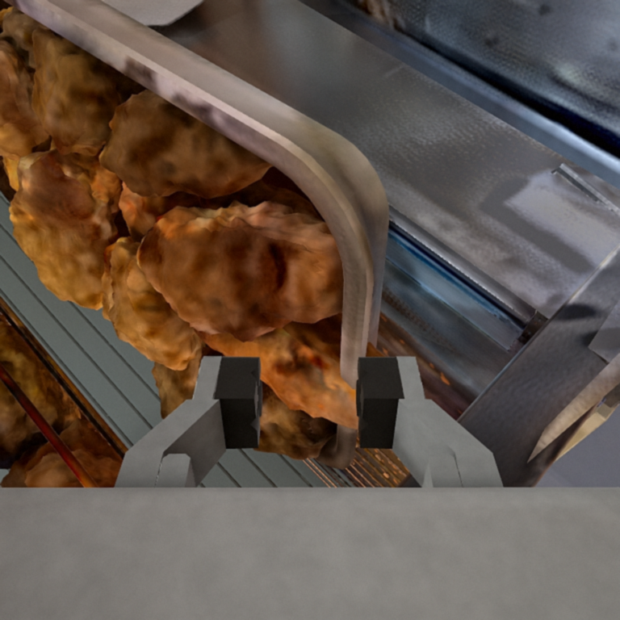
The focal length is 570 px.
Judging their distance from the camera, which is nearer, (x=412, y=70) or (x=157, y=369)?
(x=157, y=369)

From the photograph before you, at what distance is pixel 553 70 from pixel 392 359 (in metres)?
0.263

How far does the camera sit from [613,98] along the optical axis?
1.020ft

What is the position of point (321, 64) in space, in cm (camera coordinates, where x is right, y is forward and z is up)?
(0.7, 35.6, 15.3)

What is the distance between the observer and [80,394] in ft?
1.022

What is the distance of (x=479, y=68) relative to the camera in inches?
14.19

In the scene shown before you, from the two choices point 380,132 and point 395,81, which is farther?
point 395,81

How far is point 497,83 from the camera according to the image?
358mm

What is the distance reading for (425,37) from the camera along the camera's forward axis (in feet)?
1.236

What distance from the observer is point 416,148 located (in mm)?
318

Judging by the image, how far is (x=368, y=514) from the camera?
0.321 ft

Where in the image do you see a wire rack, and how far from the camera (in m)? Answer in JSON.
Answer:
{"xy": [101, 429], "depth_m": 0.276}

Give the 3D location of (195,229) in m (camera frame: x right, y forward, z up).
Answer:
(-0.041, 0.205, 0.029)

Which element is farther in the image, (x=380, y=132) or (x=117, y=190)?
(x=380, y=132)

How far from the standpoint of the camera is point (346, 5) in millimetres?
409

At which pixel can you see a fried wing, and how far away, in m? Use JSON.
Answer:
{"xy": [47, 207], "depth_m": 0.266}

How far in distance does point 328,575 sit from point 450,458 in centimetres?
3.9

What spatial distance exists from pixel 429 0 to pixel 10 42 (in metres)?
0.244

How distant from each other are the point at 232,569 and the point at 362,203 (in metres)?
0.119
